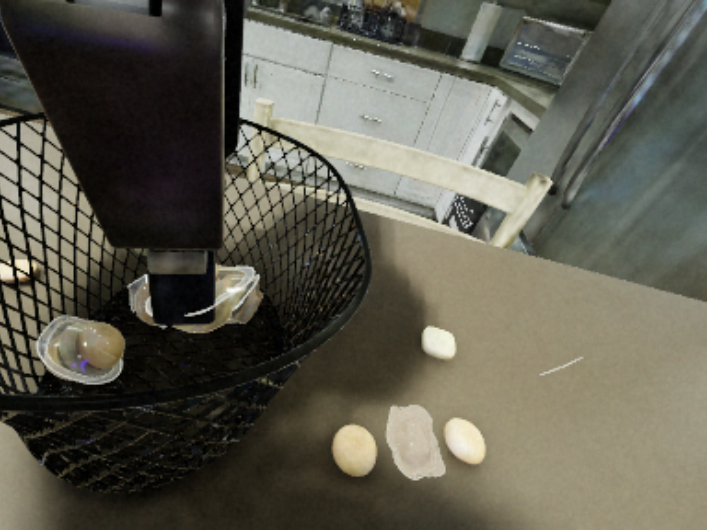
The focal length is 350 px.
> What's the actual width across the empty wrapper at (411, 429) (mm)?
Approximately 26 millimetres
> If you measured from the camera, would the black wire basket at (15, 409) or the bun at (457, 438) be closer?
The black wire basket
> which of the wooden chair at (514, 203) and the empty wrapper at (411, 429) does the camera see from farther away
The wooden chair
